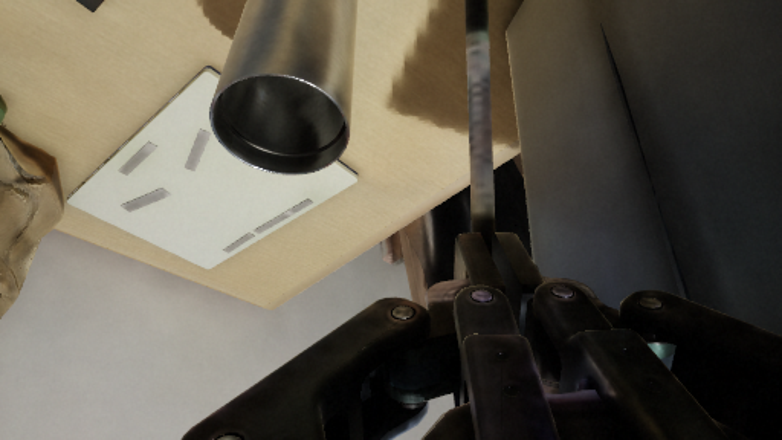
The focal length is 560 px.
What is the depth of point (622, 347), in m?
0.099
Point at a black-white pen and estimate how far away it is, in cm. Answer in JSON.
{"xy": [477, 71], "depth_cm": 17.8}
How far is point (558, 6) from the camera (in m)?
0.389
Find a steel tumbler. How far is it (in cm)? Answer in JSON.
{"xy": [271, 81], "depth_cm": 38.5}
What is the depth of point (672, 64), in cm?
25.7
